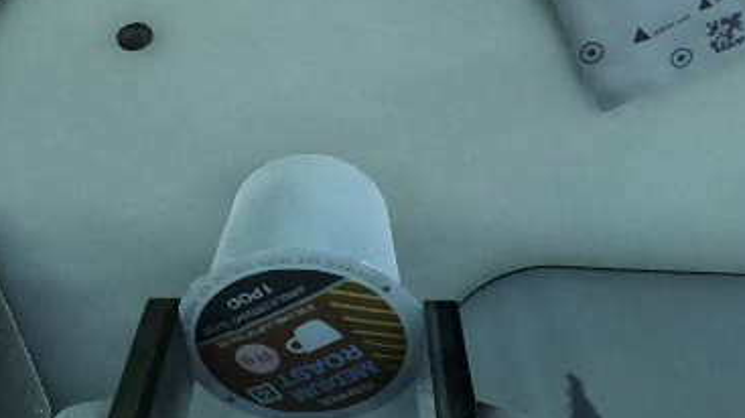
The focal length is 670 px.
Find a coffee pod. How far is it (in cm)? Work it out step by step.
Pixel: (340, 313)
Endpoints: (185, 333), (395, 261)
Span in pixels = √((395 − 185)² + (333 − 261)²) = 222 px
True span ≈ 4.5 cm
Distance = focal length × true span ÷ span in pixels = 670 × 4.5 ÷ 222 = 13.6 cm
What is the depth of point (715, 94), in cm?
19.6
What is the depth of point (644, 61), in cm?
18.5
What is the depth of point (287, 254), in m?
0.116
